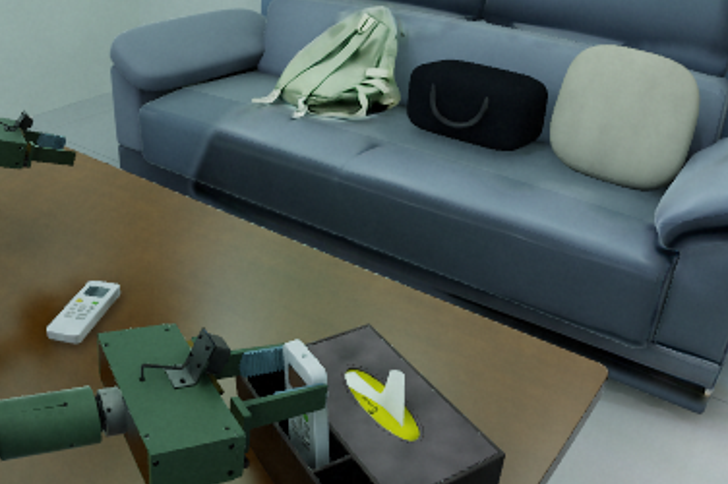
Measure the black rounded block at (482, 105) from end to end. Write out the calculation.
Actual size ≈ 37.0 cm
Endpoints: (408, 88), (543, 120)
Size in the image = √((543 - 408)² + (120 - 88)²) = 139 px
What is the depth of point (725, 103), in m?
1.618
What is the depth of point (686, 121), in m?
1.498
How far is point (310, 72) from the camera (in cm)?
191.2
